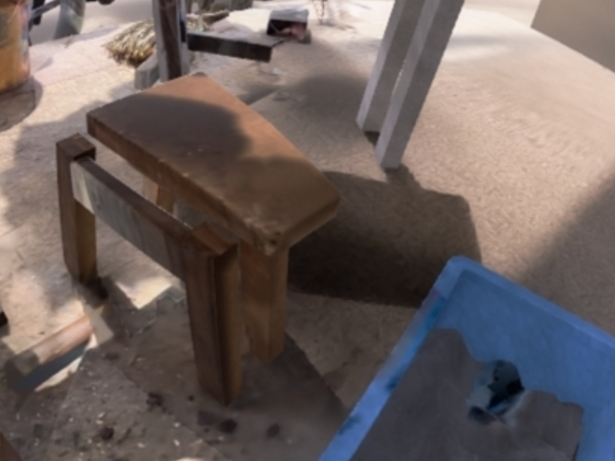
Question: How far is point (431,23) from me, looking through this camera?
Answer: The depth of point (431,23) is 681 millimetres.

Question: What's the range from the camera to point (400,86)?
Answer: Relative to the camera, point (400,86) sits at a depth of 835 millimetres.

Question: Find the depth of point (508,305).
Answer: In this image, the depth of point (508,305) is roughly 529 millimetres.

Question: Compute the norm of the vector from point (508,305) to point (400,86).
Answer: Point (508,305) and point (400,86) are 475 millimetres apart.

Question: Next: point (232,274) or point (377,152), which is closer to the camera?
Answer: Looking at point (232,274) and point (377,152), the camera sits closer to point (232,274).

